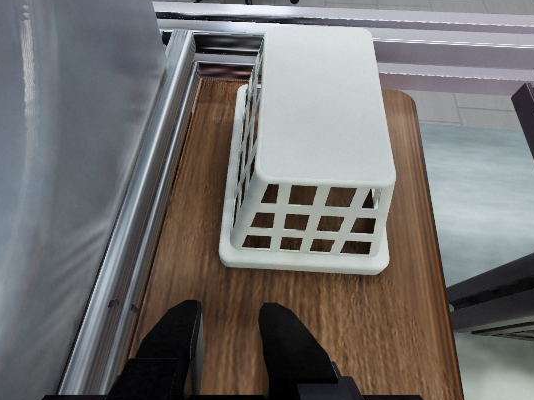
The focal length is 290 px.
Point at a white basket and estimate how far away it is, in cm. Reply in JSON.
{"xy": [326, 124], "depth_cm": 13.8}
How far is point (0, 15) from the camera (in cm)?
8.7
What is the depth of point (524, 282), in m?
0.214
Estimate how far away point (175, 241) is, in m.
0.185
